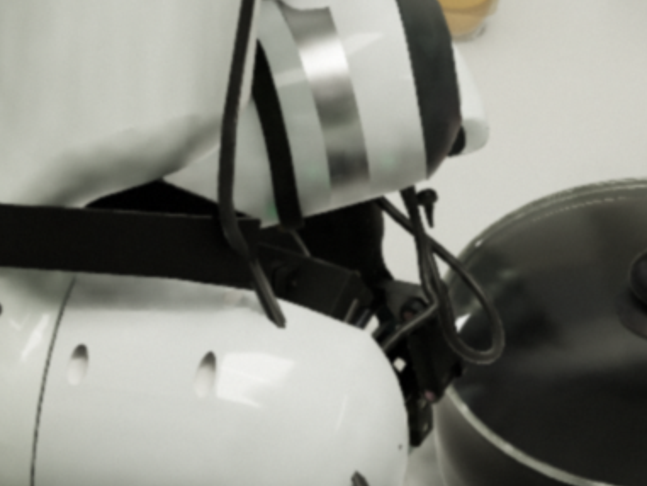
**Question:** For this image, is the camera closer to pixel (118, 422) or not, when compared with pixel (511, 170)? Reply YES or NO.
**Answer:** YES

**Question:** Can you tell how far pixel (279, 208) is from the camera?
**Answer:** 243 centimetres from the camera.

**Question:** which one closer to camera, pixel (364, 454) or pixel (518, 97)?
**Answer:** Pixel (364, 454) is nearer the lens.

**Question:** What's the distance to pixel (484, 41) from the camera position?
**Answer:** Its depth is about 324 centimetres.

